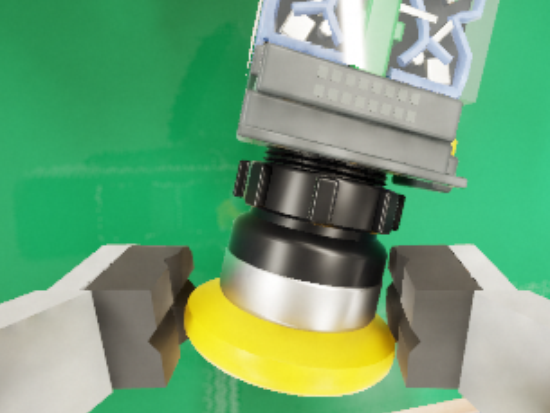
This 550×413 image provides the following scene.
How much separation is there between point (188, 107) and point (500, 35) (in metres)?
0.100

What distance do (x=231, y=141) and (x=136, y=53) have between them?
0.033 metres

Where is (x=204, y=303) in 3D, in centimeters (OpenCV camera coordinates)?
(-1.1, 1.6, 6.3)

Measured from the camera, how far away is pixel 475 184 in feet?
0.380

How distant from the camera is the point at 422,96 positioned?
0.052 m

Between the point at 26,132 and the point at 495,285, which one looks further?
the point at 26,132

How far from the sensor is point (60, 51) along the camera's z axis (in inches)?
3.84

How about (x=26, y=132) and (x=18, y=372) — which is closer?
(x=18, y=372)

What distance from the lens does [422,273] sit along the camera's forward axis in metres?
0.053

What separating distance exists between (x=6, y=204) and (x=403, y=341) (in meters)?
0.105

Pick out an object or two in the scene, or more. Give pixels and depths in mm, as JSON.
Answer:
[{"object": "yellow-capped button", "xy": [339, 56], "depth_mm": 50}]

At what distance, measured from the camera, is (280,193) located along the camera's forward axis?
56 millimetres

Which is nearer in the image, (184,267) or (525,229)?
(184,267)

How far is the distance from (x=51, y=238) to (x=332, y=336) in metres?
0.087

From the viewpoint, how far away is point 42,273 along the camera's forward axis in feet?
0.357

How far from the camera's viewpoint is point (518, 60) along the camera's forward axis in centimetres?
10.8

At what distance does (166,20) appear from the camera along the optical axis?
0.097 metres

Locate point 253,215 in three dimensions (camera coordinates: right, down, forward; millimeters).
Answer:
(-3, 1, 63)
